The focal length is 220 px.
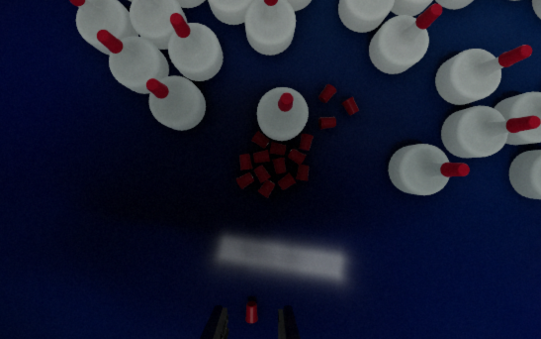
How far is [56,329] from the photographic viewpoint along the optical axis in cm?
14.9

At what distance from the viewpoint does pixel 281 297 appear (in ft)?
0.50

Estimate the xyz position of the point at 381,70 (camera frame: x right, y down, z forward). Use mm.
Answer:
(77, -68, 152)

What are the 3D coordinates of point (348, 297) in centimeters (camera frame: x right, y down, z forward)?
(5.3, 8.7, 15.3)

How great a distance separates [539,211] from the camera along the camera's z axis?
6.13 inches

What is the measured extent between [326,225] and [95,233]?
159 millimetres

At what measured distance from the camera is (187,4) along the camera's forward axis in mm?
146

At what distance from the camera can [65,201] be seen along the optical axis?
0.15m

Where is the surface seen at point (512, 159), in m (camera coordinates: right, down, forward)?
(0.168, -0.008, 0.155)

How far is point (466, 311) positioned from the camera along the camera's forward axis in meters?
0.15

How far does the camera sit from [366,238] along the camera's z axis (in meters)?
0.15

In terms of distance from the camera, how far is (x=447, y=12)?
6.05 inches

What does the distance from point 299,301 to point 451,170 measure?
0.12m

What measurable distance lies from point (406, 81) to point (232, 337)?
0.21 metres

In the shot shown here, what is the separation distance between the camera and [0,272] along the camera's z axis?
0.15 meters

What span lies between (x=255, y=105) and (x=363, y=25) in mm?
88

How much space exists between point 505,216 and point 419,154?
0.08m

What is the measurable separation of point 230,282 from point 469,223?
16.9 centimetres
